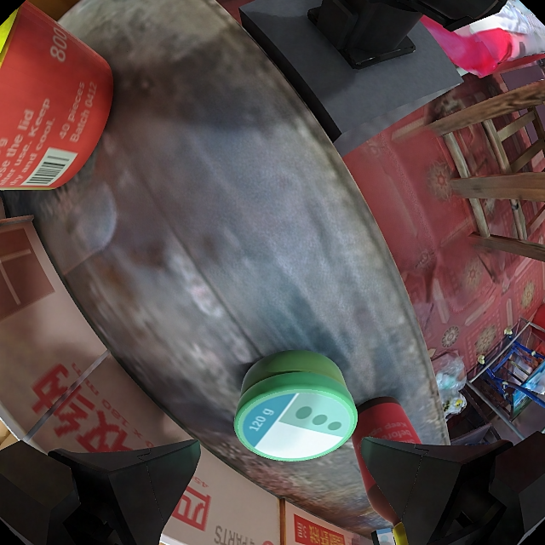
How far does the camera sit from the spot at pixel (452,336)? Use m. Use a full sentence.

In camera coordinates, the spot at pixel (452,336) has a depth of 1.080 m.

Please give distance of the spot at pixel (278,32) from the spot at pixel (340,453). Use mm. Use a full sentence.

As the crow flies, the spot at pixel (278,32) to the spot at pixel (340,453) is 399 mm.

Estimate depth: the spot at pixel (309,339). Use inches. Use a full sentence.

The estimated depth of the spot at pixel (309,339) from the camera is 7.3 in.

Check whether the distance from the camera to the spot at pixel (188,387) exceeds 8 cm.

Yes.

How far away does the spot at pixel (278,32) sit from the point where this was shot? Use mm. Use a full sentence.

In this image, the depth of the spot at pixel (278,32) is roughly 128 mm.

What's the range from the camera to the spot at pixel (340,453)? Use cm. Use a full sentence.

The camera is separated from the spot at pixel (340,453) by 22.7 cm.

